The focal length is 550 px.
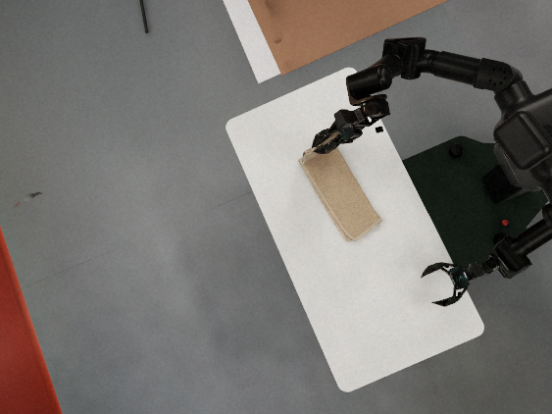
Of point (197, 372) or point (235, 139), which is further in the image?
point (197, 372)

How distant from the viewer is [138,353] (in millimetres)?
2969

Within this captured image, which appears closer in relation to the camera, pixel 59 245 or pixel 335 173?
pixel 335 173

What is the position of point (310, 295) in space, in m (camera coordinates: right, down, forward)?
(0.134, 0.348, 2.151)

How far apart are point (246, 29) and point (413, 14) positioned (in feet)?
3.15

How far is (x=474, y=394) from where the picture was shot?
2.78 meters

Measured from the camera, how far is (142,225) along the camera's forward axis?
10.140 feet

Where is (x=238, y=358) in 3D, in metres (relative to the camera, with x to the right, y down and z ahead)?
(-0.199, 0.809, 2.917)

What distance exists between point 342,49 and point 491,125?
92.4 centimetres

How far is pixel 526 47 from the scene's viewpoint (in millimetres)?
3063

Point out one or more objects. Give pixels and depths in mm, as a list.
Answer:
- long beige towel (318, 171): 2227 mm

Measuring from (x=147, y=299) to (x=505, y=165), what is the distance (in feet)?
6.49

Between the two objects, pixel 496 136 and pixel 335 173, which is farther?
pixel 335 173

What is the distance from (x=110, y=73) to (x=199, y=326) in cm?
158.5

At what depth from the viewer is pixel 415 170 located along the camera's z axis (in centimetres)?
268.8

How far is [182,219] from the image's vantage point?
10.089 feet

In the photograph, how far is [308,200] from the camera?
2.22 meters

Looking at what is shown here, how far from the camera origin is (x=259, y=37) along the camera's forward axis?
3.22m
